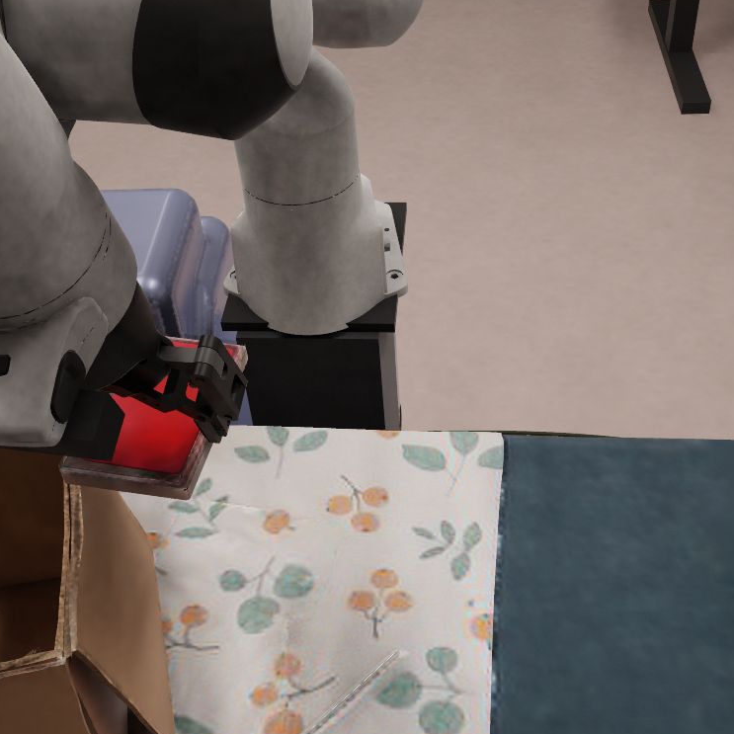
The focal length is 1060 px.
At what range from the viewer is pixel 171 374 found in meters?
0.609

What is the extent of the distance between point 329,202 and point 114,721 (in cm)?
47.4

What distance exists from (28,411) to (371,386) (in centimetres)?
61.8

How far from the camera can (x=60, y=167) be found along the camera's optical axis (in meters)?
0.431

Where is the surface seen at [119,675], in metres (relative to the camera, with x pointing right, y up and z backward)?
(-0.150, -0.186, -0.640)

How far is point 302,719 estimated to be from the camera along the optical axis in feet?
2.398

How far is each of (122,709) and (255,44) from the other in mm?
490

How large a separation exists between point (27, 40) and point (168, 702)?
470 mm

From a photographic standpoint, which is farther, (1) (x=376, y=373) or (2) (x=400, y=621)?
(1) (x=376, y=373)

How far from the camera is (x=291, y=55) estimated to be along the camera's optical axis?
1.446 ft

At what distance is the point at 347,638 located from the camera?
0.777m

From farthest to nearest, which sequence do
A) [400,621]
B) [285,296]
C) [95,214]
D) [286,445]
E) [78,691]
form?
[285,296]
[286,445]
[400,621]
[78,691]
[95,214]

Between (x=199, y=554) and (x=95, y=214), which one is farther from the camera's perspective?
(x=199, y=554)

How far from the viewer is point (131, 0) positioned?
0.415 meters

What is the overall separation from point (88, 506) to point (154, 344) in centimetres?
17.7

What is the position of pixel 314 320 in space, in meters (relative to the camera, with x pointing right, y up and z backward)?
(-0.050, 0.044, -1.013)

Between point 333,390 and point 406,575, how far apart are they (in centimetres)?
29.9

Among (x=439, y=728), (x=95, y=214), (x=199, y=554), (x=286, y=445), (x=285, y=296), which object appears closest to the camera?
(x=95, y=214)

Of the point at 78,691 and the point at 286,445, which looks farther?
the point at 286,445

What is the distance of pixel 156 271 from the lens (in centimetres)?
111.3

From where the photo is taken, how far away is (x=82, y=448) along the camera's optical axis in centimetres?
49.5

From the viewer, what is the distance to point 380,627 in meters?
0.782

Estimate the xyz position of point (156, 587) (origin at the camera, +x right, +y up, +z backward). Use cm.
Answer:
(-15.8, -16.6, -79.6)
